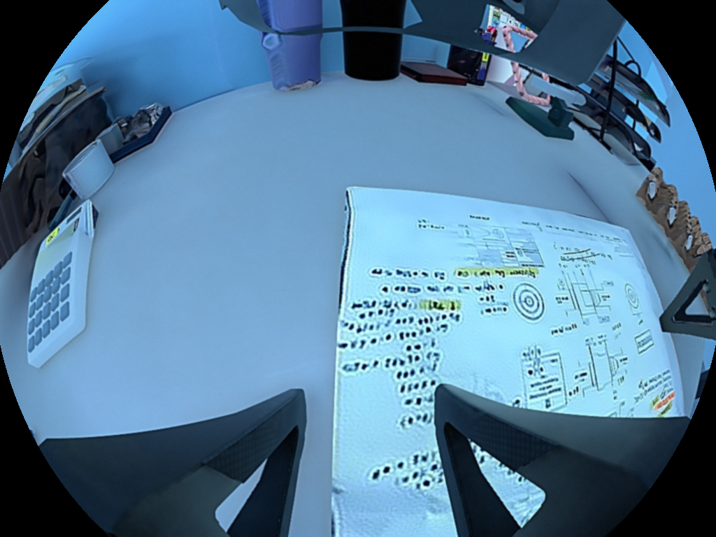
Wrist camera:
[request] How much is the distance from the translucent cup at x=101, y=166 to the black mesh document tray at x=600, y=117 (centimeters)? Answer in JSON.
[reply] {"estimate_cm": 87.5}
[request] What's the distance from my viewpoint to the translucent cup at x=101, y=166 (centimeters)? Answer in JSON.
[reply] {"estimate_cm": 16.7}
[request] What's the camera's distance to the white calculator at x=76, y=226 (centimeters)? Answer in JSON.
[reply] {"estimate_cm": 12.1}
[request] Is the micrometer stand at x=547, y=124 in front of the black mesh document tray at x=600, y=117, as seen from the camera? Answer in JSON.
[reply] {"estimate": true}
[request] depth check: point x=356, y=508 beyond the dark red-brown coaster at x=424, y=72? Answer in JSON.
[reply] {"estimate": false}
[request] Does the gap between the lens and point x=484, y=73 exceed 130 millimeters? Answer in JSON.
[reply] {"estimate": true}
